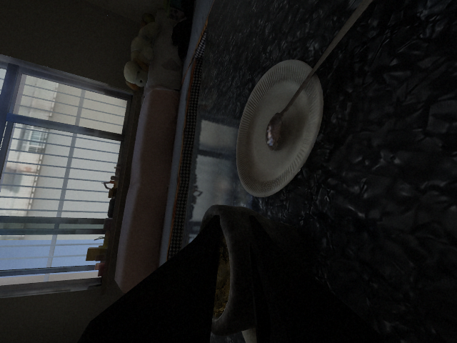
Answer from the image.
(1) For alignment with the point at column 368, row 179, how should the TCP move across and up or down in its own frame? In millimetres, please.
Solution: 105 millimetres to the right and 6 millimetres up
(2) Looking at this frame, how far are the fingertips from the point at column 230, row 89? In millimetres, please.
Solution: 413 millimetres
(3) How much more forward travel do the fingers need to be level with the long metal spoon @ column 272, row 143? In millimetres, please.
Solution: 152 millimetres
